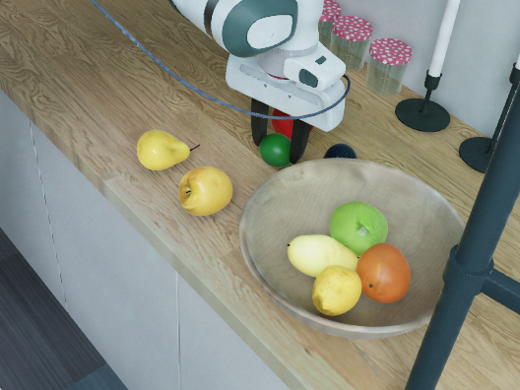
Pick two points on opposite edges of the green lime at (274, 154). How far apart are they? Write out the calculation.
Physical span: about 5.6 cm
Edges: (274, 167), (275, 133)
Apparent span = sqrt((275 - 274)^2 + (167 - 133)^2) = 34 px
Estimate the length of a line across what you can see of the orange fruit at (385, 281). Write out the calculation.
Physical span: about 8.2 cm
Edges: (374, 244), (392, 302)
Apparent span = sqrt((392 - 374)^2 + (302 - 244)^2) = 61 px
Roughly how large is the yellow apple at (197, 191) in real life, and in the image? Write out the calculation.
Physical span: about 8.2 cm
Edges: (179, 191), (232, 191)
Apparent span = 232 - 179 = 53 px
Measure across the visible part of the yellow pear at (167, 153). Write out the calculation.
Physical span: about 8.3 cm
Edges: (138, 143), (185, 160)
Apparent span = sqrt((185 - 138)^2 + (160 - 143)^2) = 50 px
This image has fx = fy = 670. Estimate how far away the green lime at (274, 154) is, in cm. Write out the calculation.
Depth = focal length * physical span / apparent span = 670 * 5.6 / 34 = 110.4 cm
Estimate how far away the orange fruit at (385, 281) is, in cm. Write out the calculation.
Depth = focal length * physical span / apparent span = 670 * 8.2 / 61 = 90.1 cm
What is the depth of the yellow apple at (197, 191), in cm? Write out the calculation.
Depth = focal length * physical span / apparent span = 670 * 8.2 / 53 = 103.7 cm
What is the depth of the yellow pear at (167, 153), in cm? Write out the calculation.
Depth = focal length * physical span / apparent span = 670 * 8.3 / 50 = 111.2 cm
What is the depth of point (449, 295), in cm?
61.3
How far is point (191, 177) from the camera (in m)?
1.011
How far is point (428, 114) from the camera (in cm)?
132.0
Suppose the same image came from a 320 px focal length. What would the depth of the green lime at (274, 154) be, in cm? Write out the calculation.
Depth = focal length * physical span / apparent span = 320 * 5.6 / 34 = 52.7 cm
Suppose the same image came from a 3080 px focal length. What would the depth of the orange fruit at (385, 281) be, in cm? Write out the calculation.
Depth = focal length * physical span / apparent span = 3080 * 8.2 / 61 = 414.0 cm
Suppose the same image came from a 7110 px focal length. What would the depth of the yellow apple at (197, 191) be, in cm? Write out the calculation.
Depth = focal length * physical span / apparent span = 7110 * 8.2 / 53 = 1100.0 cm
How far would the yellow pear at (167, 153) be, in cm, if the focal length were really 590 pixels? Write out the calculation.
Depth = focal length * physical span / apparent span = 590 * 8.3 / 50 = 97.9 cm
